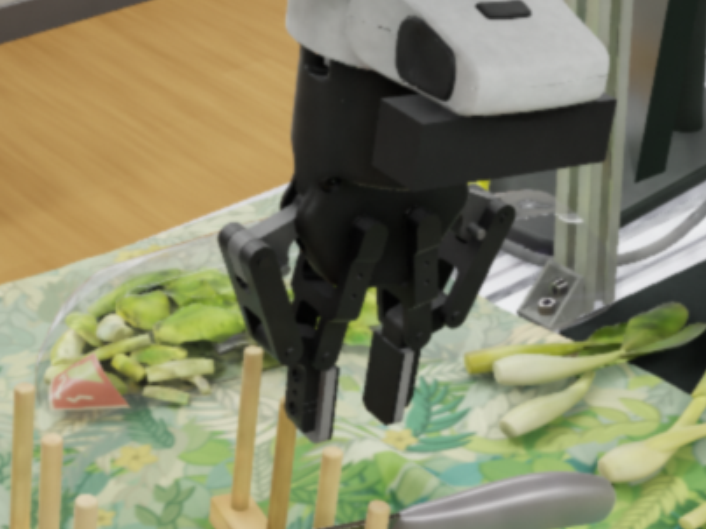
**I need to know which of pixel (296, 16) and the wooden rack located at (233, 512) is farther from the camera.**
The wooden rack located at (233, 512) is farther.

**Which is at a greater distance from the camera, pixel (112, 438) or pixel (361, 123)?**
Pixel (112, 438) is deeper.

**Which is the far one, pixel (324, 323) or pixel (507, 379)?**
Pixel (507, 379) is further.

